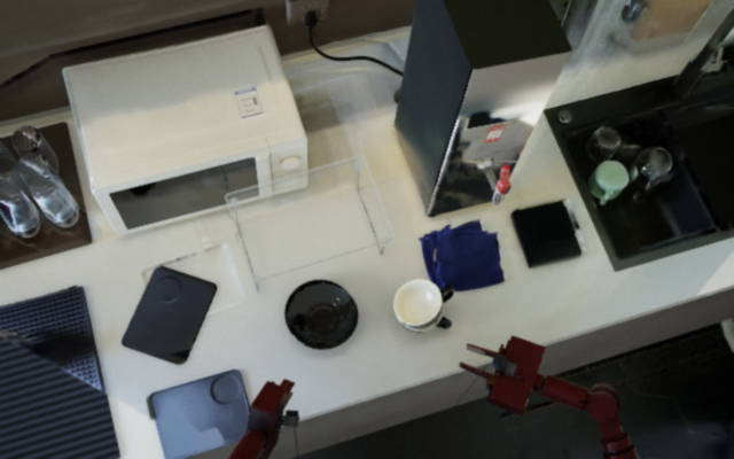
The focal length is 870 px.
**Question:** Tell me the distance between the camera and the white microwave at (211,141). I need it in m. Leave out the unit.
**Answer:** 1.77

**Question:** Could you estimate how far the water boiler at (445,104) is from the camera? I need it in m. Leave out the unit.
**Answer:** 1.63

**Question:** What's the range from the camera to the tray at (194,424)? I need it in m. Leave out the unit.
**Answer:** 1.80

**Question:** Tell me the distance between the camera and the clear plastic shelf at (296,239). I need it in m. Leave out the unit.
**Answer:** 1.83

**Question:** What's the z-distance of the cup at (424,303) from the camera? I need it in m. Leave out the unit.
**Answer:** 1.88

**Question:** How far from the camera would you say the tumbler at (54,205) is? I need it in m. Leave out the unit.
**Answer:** 1.79

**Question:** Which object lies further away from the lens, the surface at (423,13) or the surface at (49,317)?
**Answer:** surface at (49,317)

